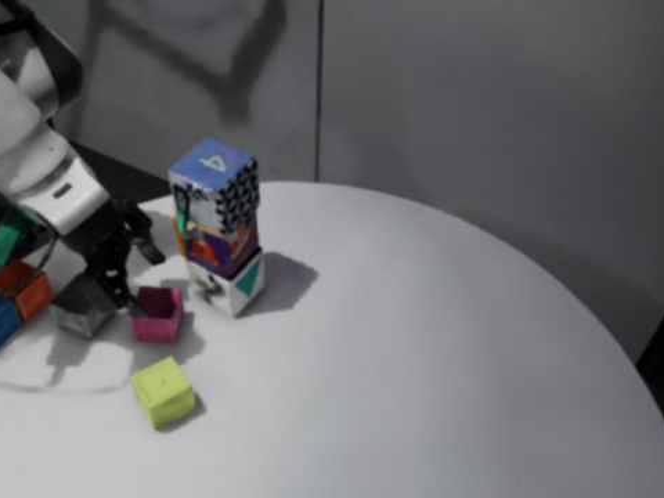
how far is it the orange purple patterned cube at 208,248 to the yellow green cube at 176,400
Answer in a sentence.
It comes to 0.19 metres.
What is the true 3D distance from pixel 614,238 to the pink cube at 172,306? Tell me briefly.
Straight line: 1.08 metres.
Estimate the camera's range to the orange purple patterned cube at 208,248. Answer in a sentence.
It's roughly 0.87 metres from the lens.
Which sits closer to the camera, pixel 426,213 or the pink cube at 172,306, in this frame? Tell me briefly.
Closer: the pink cube at 172,306
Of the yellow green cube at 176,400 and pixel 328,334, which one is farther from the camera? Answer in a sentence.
Pixel 328,334 is the farther one.
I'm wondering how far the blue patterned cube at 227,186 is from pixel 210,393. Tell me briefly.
Roughly 0.27 metres in a straight line.
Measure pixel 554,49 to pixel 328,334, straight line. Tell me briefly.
Just about 0.79 metres.
